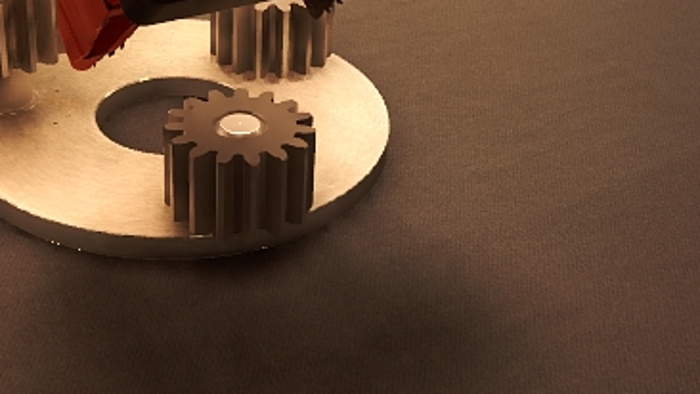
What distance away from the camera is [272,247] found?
367 mm

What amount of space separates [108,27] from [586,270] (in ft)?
0.49

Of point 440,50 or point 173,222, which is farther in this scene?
point 440,50

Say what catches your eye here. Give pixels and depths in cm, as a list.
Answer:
- planetary gear [276, 163]: 34.5 cm

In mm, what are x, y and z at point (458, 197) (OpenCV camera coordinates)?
(33, 0, 394)

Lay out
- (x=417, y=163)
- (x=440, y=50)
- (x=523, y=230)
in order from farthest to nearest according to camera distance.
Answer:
1. (x=440, y=50)
2. (x=417, y=163)
3. (x=523, y=230)

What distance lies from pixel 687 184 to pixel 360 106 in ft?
0.34

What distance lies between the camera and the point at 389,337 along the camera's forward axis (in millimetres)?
337

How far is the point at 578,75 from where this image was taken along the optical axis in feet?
1.52

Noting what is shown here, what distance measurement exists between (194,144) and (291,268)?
44 millimetres

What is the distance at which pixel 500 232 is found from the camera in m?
0.38

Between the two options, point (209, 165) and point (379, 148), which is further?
point (379, 148)

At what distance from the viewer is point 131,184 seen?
0.38 metres

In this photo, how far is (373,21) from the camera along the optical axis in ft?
1.62

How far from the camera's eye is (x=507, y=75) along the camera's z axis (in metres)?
0.46

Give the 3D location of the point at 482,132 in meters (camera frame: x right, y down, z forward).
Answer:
(0.043, -0.021, 0.427)

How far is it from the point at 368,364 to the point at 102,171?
106 millimetres

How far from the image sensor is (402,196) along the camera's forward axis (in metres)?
0.39
